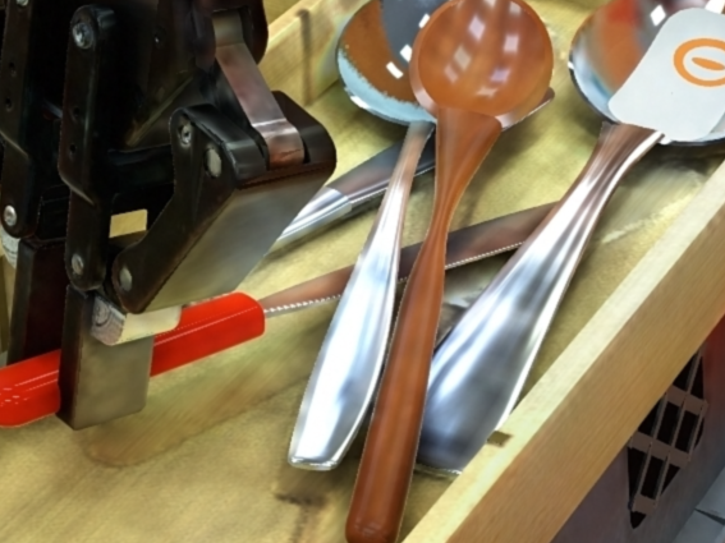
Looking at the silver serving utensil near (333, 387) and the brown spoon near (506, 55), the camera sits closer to the silver serving utensil.
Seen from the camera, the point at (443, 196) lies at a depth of 24.7 inches.
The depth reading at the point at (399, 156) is 25.7 inches.
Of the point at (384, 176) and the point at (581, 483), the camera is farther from the point at (384, 176).
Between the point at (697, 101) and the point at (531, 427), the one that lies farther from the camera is the point at (697, 101).
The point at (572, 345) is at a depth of 21.7 inches.
